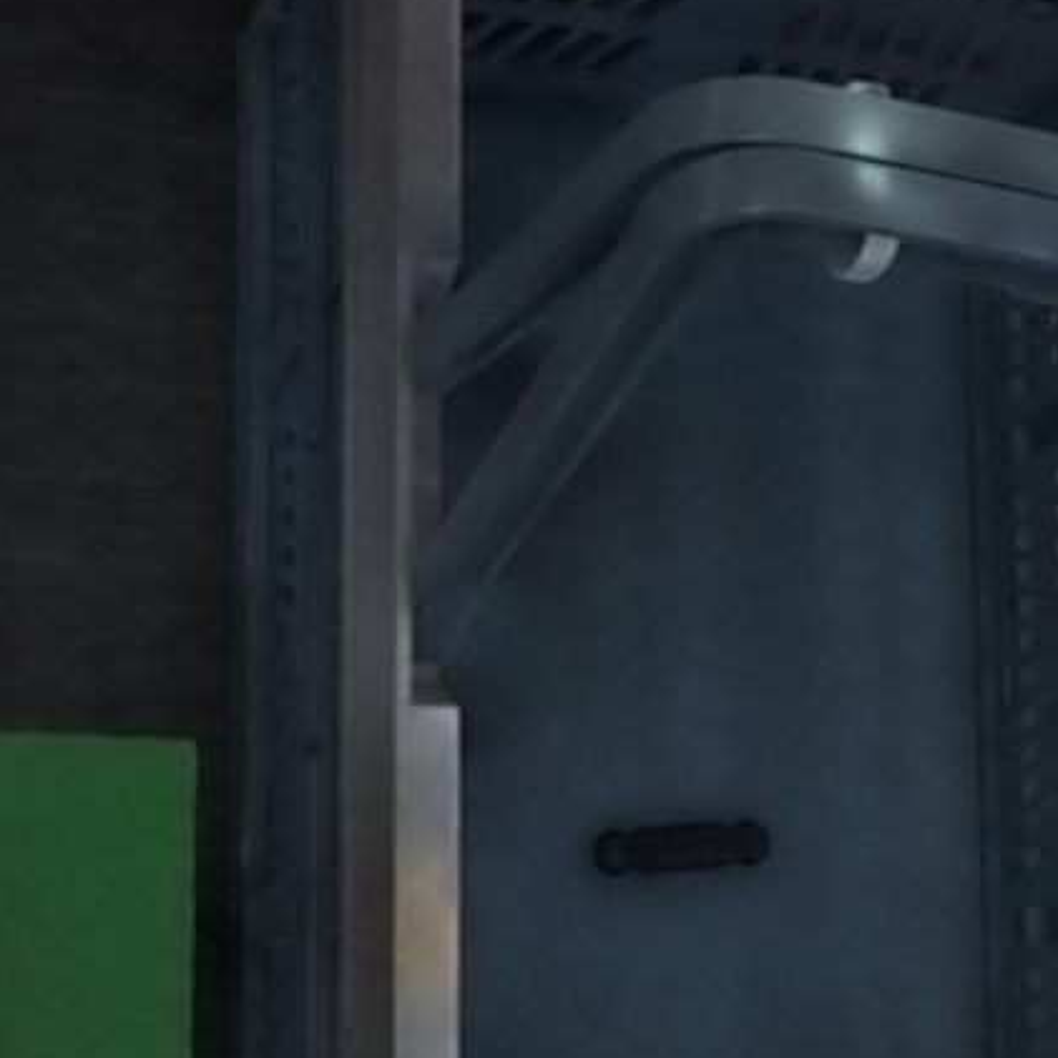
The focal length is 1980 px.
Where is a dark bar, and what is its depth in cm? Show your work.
Position in the image: (611, 858)
Edge pixels: (593, 854), (771, 841)
Apparent span = sqrt((771 - 593)^2 + (854 - 841)^2) = 178 px
True span ≈ 4.3 cm
Distance from the camera = focal length * true span / apparent span = 1980 * 4.3 / 178 = 47.8 cm
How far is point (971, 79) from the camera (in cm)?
46.6
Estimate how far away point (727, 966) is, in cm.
47.0
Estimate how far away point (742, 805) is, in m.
0.475
